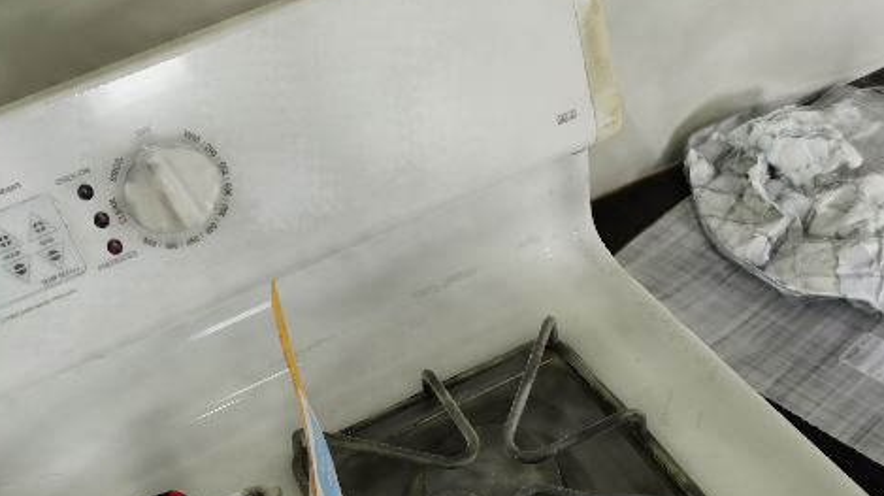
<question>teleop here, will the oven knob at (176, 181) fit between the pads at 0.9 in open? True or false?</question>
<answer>false</answer>
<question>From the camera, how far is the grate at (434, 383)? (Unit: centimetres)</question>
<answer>The camera is 57.5 cm from the grate at (434, 383).</answer>
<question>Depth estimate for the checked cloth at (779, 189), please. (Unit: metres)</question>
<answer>Approximately 0.880 m.</answer>
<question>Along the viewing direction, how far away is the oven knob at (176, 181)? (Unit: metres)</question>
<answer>0.469 m, roughly.</answer>
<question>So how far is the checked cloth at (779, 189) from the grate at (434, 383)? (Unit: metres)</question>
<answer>0.524 m</answer>
